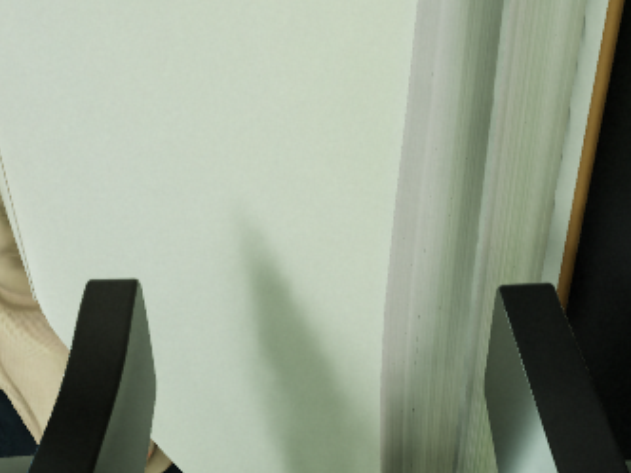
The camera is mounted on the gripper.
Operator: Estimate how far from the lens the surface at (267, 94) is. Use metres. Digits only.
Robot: 0.121
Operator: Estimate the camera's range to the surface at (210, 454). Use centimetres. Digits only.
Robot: 21.5
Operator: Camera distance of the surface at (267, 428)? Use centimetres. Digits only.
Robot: 17.4
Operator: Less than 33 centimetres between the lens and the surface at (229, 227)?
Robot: yep
